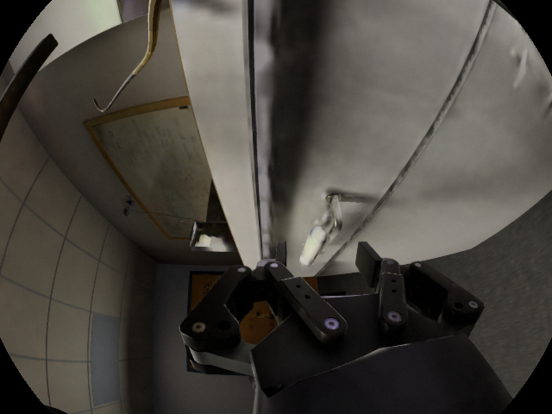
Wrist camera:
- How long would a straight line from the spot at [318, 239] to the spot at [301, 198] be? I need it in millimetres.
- 43 millimetres
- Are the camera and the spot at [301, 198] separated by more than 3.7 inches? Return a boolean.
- true
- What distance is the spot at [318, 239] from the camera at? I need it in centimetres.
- 19.9 centimetres
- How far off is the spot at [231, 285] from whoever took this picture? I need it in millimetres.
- 96 millimetres
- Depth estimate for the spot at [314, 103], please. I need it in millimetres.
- 110 millimetres
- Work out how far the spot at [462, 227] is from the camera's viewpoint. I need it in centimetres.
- 31.7 centimetres
